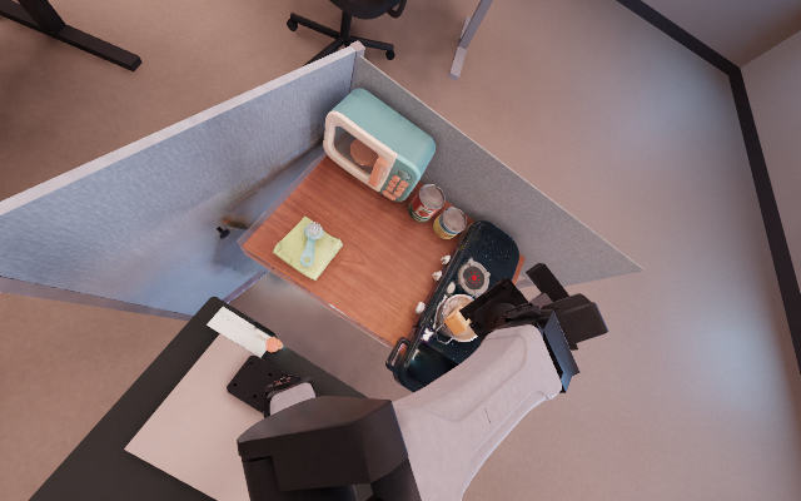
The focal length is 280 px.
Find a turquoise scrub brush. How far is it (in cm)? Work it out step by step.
Pixel: (309, 229)
Edge pixels: (301, 265), (317, 222)
Span in the image = sqrt((317 - 301)**2 + (265 - 222)**2) = 46 px
True span ~ 10.0 cm
Distance from the camera = focal length * true span / span in the image = 280 * 10.0 / 46 = 60.9 cm
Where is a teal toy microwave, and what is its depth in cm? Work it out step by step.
Pixel: (384, 135)
Edge pixels: (329, 111), (420, 176)
Span in the image = sqrt((420 - 329)**2 + (176 - 111)**2) = 112 px
True span ~ 22.4 cm
Distance from the camera = focal length * true span / span in the image = 280 * 22.4 / 112 = 56.0 cm
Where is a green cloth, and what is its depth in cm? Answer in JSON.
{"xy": [323, 251], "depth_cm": 62.4}
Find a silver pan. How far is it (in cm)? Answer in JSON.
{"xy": [462, 298], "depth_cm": 62.9}
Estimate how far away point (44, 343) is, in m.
0.975
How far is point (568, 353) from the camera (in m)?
0.293
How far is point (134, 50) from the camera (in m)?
1.357
